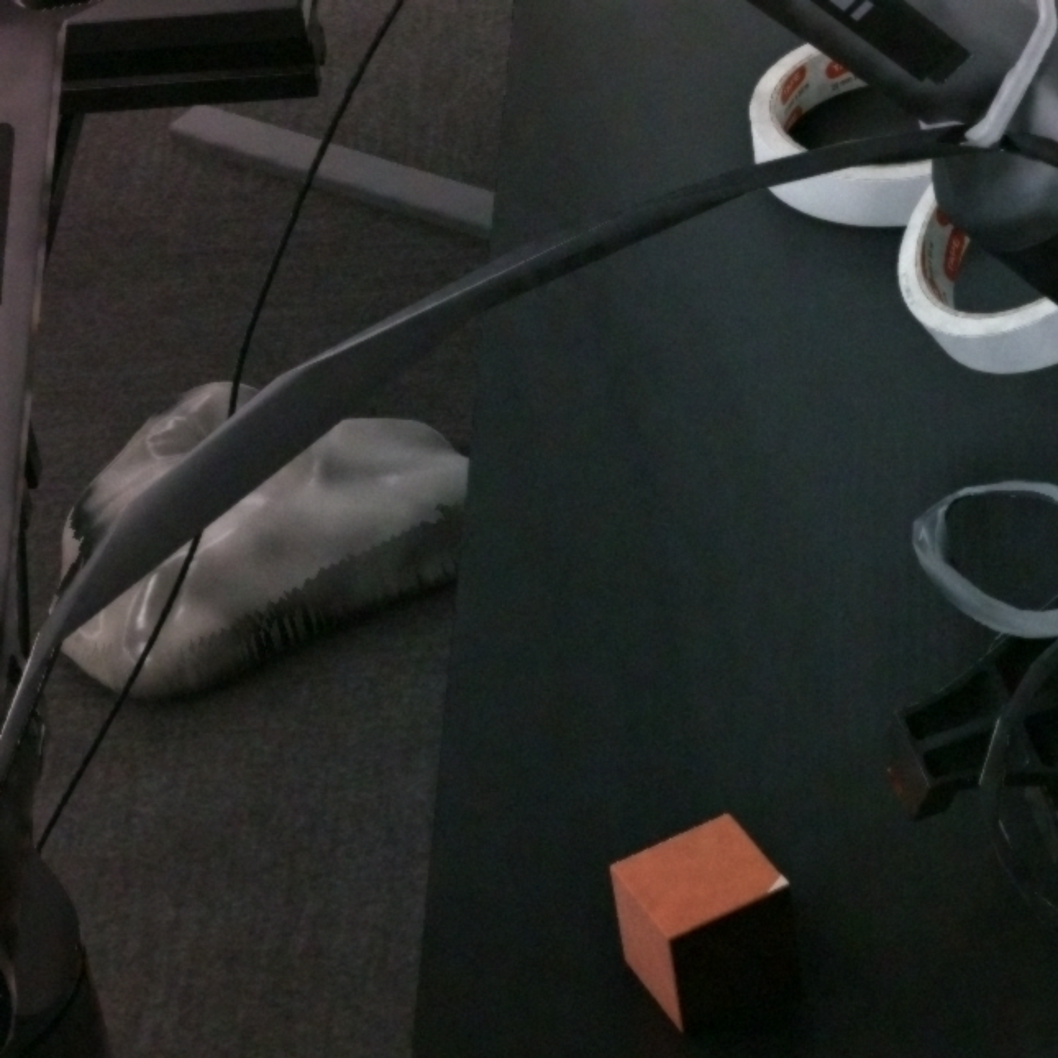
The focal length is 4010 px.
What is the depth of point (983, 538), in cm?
115.4
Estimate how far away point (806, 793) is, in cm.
107.8
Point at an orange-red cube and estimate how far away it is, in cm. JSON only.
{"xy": [683, 907], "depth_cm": 99.8}
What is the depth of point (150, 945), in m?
2.109
